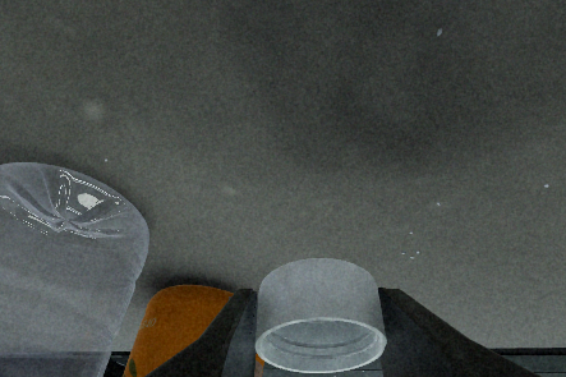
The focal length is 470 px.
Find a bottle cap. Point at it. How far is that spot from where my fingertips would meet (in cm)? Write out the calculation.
Where the fingertips would meet: at (320, 286), depth: about 11.1 cm
Bottle cap: at (317, 331), depth: about 12.6 cm
Ahead = object depth - fingertip depth = 12.6 - 11.1 = 1.5 cm
Right of the fingertips: about 0.0 cm
Down from the fingertips: about 1.6 cm
Distance = sqrt(ahead^2 + right^2 + down^2) = sqrt(1.5^2 + 0.0^2 + 1.6^2) = 2.2 cm
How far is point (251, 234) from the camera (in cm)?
18.3
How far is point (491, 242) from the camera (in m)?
0.160
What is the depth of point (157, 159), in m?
0.152
